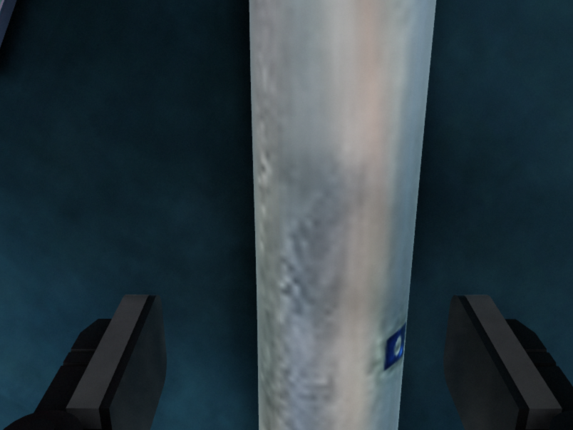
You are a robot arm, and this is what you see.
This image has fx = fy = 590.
Q: Tell me the distance between the surface at x=421, y=204 and the surface at x=416, y=362.
A: 50 millimeters
Q: Tell me the distance between the surface at x=45, y=307 and the surface at x=398, y=282.
A: 102 millimeters
Q: Tell me the distance between the surface at x=513, y=220 and the surface at x=55, y=233.
A: 123 millimeters
Q: Give the depth of the surface at x=421, y=204 relative to the camera.
A: 154 millimeters
Q: Tell me the distance between the camera and the surface at x=513, y=220.
A: 155 millimeters
Q: Quick one: the surface at x=398, y=282 nearer the lens than the surface at x=55, y=233?
A: yes
Q: Tell me whether the surface at x=294, y=170 is closer to the camera than the surface at x=45, y=307.
A: yes
Q: Depth reading at the surface at x=416, y=362?
A: 173 millimeters
